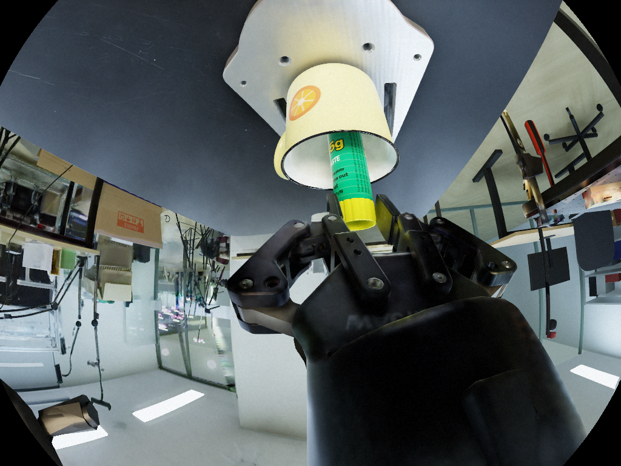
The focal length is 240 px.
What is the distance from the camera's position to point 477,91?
0.196 m

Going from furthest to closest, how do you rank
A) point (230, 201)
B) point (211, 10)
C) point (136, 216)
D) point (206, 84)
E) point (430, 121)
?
point (136, 216) → point (230, 201) → point (430, 121) → point (206, 84) → point (211, 10)

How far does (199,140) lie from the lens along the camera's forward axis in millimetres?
290

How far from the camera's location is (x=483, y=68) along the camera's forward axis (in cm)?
16.1

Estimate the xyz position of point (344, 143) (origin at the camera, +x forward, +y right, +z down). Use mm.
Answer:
(173, 26, -69)

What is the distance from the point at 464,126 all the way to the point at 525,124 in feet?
1.011

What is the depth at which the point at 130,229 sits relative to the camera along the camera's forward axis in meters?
1.163

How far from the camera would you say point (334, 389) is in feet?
0.142

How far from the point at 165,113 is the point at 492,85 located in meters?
0.391

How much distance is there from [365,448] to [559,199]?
1.675 ft

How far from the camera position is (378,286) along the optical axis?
0.247 feet

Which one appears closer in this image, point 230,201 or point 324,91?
point 324,91

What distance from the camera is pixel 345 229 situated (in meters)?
0.118

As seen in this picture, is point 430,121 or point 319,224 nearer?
point 319,224

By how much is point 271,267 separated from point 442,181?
0.484 m

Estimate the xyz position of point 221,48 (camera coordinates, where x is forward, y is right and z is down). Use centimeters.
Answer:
(15.6, -7.9, -16.5)

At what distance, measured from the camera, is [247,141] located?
0.307m
